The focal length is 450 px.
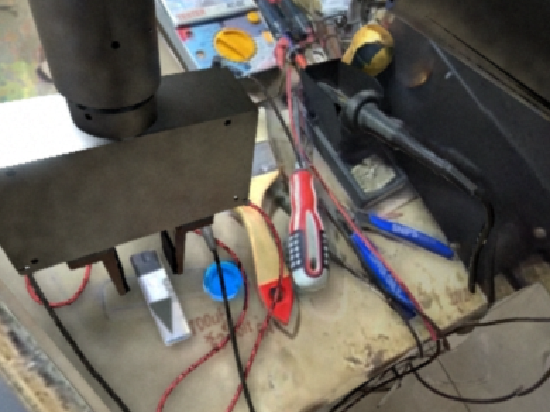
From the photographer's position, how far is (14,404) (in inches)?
7.24

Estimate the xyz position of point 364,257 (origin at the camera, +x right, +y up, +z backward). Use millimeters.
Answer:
(82, -47, -405)

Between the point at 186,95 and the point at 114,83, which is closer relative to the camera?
the point at 114,83

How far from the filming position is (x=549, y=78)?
0.175m

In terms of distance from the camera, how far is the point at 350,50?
0.451 meters

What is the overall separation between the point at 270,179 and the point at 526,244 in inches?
9.05

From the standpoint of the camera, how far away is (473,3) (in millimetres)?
163

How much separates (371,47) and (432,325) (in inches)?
10.36

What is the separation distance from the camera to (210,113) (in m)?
0.247

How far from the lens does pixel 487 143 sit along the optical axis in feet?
1.231

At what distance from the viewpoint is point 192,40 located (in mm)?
440

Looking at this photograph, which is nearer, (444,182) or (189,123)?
(189,123)

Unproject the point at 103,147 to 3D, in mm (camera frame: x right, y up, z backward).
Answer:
(-82, 28, -224)

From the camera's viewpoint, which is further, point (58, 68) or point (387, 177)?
point (387, 177)

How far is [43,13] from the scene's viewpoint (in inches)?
7.02

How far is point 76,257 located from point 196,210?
0.248 ft

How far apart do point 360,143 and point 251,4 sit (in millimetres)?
180

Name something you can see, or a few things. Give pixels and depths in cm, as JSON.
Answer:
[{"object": "blue-handled pliers", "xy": [404, 233], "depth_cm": 42.6}, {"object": "soldering iron", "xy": [358, 120], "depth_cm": 42.2}]
